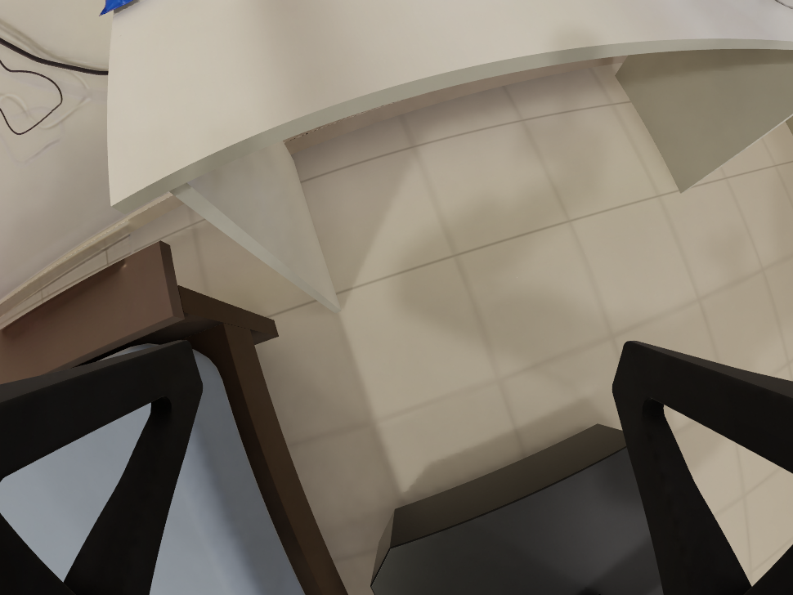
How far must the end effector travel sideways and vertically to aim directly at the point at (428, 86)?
Jog 11 millimetres to the right and 68 millimetres up.

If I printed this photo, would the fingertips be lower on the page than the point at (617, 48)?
Yes.

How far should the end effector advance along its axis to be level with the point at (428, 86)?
About 191 millimetres, forward only.

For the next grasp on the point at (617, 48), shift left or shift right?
My answer: right.

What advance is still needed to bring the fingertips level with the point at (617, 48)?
216 millimetres in the pointing direction.

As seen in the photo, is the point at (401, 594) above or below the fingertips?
In the photo, the point at (401, 594) is below the fingertips.

